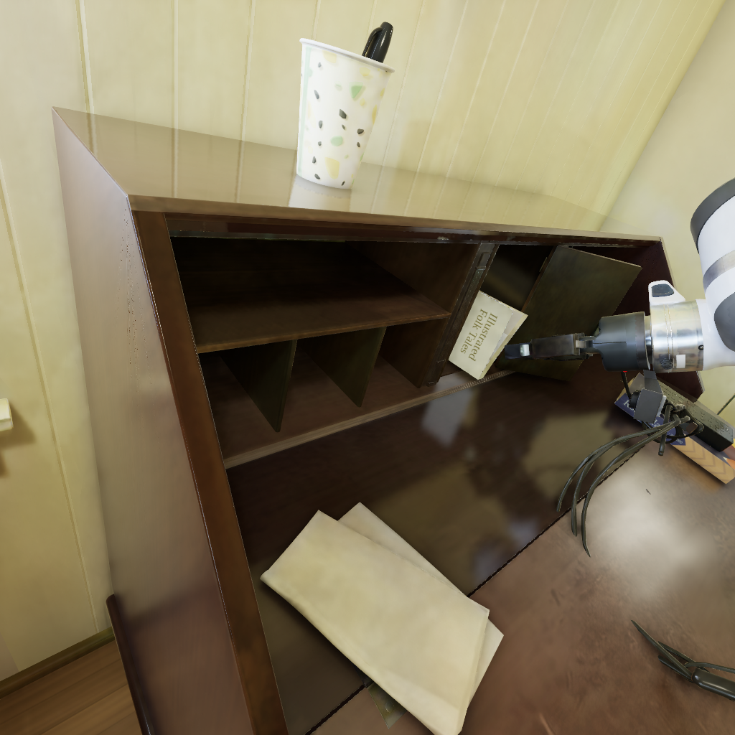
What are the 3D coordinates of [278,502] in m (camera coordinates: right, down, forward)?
(-0.085, 0.129, 0.396)

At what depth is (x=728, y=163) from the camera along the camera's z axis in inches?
42.87

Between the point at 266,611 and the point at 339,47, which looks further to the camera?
the point at 339,47

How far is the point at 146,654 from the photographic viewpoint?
0.578 meters

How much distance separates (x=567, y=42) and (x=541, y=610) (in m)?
0.966

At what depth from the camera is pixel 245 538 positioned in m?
0.358

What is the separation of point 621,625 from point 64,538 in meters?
0.845

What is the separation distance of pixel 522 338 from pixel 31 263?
2.262ft

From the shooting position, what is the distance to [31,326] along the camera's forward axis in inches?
20.15

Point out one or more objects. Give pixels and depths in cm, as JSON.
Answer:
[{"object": "folded cream sheet", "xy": [353, 583], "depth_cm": 33.7}, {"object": "white speckled paper cup", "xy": [352, 108], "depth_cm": 37.4}]

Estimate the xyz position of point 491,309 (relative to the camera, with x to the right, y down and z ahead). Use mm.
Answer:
(188, -88, 630)

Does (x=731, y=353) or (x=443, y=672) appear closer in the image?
(x=443, y=672)

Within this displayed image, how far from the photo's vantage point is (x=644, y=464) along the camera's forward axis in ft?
2.017

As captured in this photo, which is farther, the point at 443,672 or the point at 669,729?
the point at 669,729

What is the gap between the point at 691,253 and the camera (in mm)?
1180

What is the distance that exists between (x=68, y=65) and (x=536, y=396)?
730 mm

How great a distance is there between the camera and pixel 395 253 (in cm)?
60.1

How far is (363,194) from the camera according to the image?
424 millimetres
